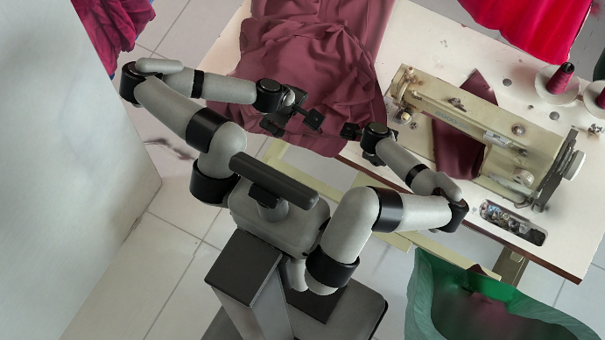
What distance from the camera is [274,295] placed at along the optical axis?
171.7 cm

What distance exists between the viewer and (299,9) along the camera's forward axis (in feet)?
7.55

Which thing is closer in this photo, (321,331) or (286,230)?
(286,230)

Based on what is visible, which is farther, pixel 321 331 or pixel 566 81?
pixel 321 331

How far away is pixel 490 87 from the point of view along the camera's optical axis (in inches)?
86.18

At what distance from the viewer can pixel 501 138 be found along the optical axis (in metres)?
1.91

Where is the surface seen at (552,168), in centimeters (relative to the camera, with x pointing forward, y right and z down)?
(189.6, 61.1, -0.3)

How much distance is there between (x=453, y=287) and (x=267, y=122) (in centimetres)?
73.5

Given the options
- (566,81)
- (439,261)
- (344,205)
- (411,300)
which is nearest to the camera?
(344,205)

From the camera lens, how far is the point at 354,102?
7.004 ft

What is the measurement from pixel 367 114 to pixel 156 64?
2.255 ft

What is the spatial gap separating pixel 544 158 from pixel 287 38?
795 mm

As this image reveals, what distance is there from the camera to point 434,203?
1593 millimetres

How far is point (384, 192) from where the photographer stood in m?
1.50

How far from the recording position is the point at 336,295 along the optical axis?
2547 millimetres

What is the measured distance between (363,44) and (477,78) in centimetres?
34.0

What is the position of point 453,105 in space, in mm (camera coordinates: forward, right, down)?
(1925, 376, -160)
